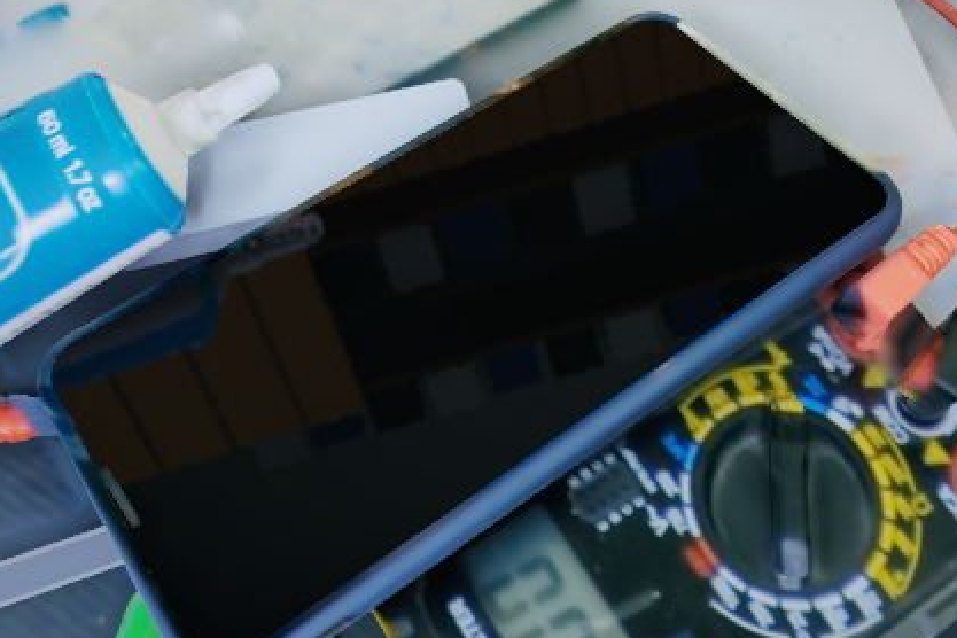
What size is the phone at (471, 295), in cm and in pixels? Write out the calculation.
Real size ≈ 15.9 cm
Edges: (115, 545), (770, 86)
Apparent size = √((770 - 115)² + (545 - 86)²) = 800 px
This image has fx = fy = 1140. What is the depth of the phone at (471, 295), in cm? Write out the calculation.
Depth = focal length · real size / apparent size = 1140 · 15.9 / 800 = 22.7 cm
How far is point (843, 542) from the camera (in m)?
0.204
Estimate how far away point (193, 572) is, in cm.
18.8
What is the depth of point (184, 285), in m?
0.226
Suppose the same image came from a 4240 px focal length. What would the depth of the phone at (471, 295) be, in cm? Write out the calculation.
Depth = focal length · real size / apparent size = 4240 · 15.9 / 800 = 84.3 cm
